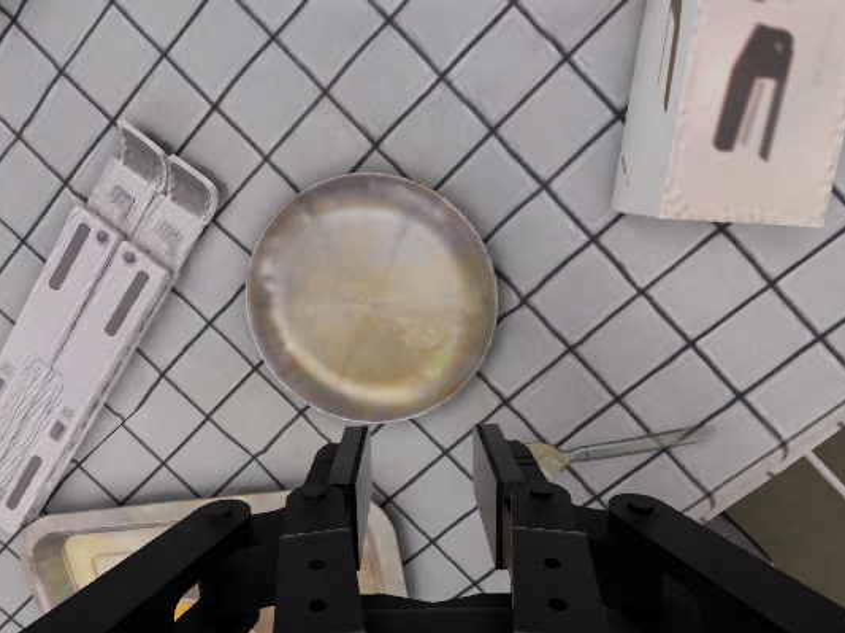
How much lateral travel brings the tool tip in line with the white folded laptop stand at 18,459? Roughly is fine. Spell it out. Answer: Twenty-five centimetres left.
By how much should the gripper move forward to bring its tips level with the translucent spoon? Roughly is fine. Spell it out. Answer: Fourteen centimetres.
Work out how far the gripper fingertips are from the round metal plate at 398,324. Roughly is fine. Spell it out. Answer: Sixteen centimetres.
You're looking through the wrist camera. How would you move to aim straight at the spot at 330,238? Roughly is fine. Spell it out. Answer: Five centimetres left, six centimetres up.
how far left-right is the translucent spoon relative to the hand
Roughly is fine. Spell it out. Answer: Twelve centimetres right.
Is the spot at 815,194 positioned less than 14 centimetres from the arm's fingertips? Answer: Nope.
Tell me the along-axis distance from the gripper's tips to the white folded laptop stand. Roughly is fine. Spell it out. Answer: Seventeen centimetres.
